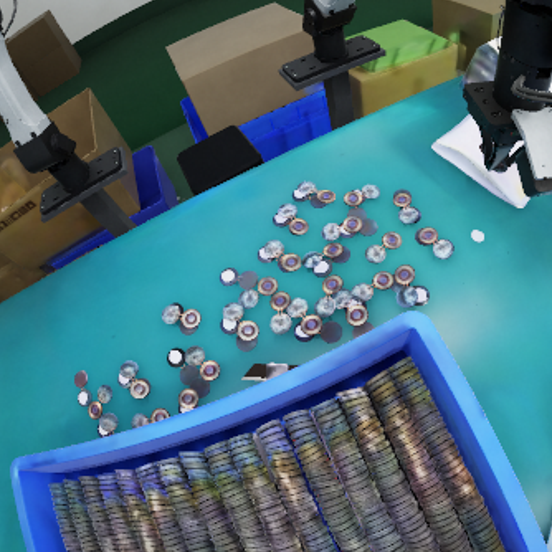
Pixel [179, 514] is more remote from the camera than pixel [519, 76] by 5.7 cm.
Measured from the camera, the closer of pixel [329, 337] and pixel [12, 197] is pixel [329, 337].
Measured in 3D, the distance from pixel [329, 337] to pixel [179, 514] is 23.7 cm.
Checking pixel [425, 75] against pixel [268, 32], the one with less depth is pixel [268, 32].
The z-distance from the camera to pixel [313, 528] is 24.9 cm.
Pixel [313, 528] lies at a distance from pixel [519, 76] of about 41.3 cm.
